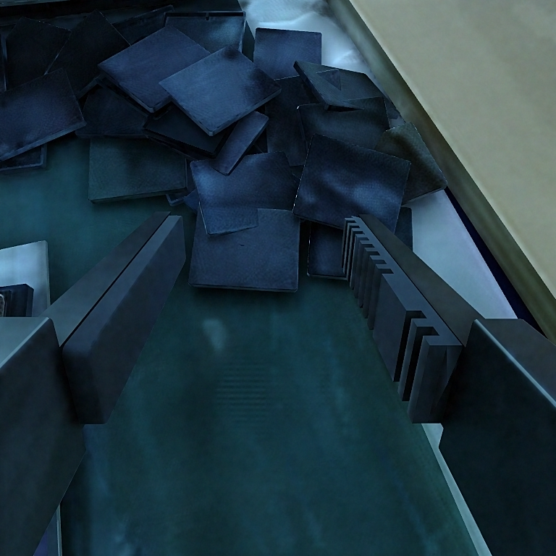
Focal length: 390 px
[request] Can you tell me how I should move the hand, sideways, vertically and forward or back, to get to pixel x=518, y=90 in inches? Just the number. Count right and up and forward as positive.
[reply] [3.4, 1.3, 2.0]
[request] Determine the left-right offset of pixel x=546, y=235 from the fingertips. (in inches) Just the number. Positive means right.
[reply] 3.1
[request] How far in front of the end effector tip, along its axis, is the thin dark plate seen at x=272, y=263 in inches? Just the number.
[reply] 0.5
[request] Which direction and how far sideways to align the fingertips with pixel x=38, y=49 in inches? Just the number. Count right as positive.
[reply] -3.1
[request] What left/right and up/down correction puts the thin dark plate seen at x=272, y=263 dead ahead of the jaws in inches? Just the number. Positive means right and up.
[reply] [0.1, -0.5]
